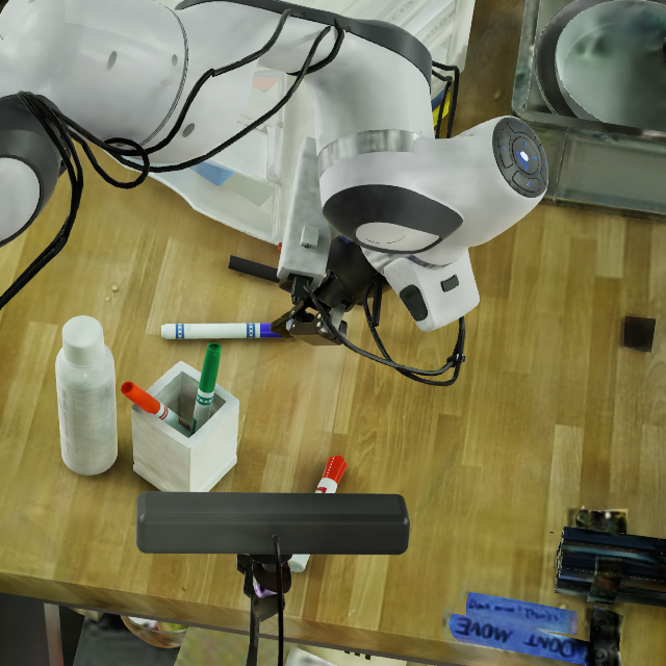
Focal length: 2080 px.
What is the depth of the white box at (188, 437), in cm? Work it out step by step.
Actual size ≈ 9.1 cm
Opposite edges: (133, 437), (237, 437)
Apparent size = 237 - 133 = 104 px
Depth = focal length × actual size / apparent size = 2080 × 9.1 / 104 = 182.0 cm
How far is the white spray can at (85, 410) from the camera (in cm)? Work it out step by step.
Actual size ≈ 5.0 cm
Opposite edges: (58, 412), (116, 409)
Apparent size = √((116 - 58)² + (412 - 409)²) = 58 px
Depth = focal length × actual size / apparent size = 2080 × 5.0 / 58 = 179.3 cm
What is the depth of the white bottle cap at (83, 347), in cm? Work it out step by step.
Actual size ≈ 4.2 cm
Opposite edges: (83, 315), (83, 366)
Apparent size = 366 - 315 = 51 px
Depth = focal length × actual size / apparent size = 2080 × 4.2 / 51 = 171.3 cm
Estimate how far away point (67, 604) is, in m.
1.86
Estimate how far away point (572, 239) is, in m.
2.06
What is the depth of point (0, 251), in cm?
200.8
